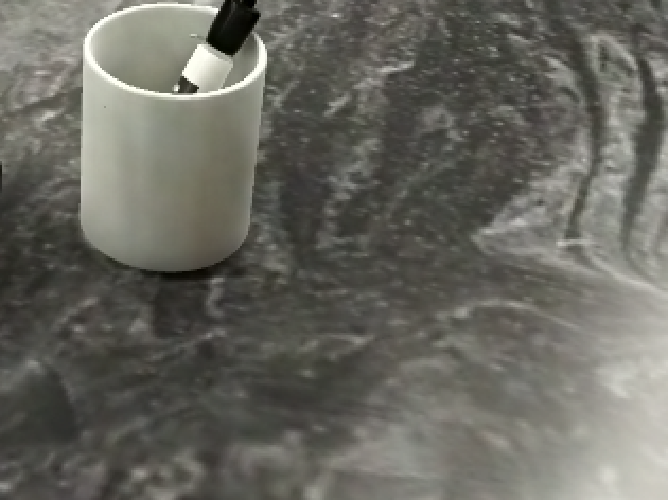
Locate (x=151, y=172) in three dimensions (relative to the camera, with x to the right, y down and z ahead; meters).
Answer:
(-0.080, -0.034, 0.817)

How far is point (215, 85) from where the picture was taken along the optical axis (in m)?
0.838

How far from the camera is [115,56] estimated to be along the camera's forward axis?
0.855 metres

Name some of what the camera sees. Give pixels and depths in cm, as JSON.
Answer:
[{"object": "white mug", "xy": [168, 215], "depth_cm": 83.1}]

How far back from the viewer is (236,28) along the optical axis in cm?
82.9

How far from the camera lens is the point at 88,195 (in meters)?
0.850

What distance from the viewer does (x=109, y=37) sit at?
2.771 ft

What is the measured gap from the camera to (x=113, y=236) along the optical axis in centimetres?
84.6

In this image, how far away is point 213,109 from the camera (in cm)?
80.2

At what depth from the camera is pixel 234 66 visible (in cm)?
86.1
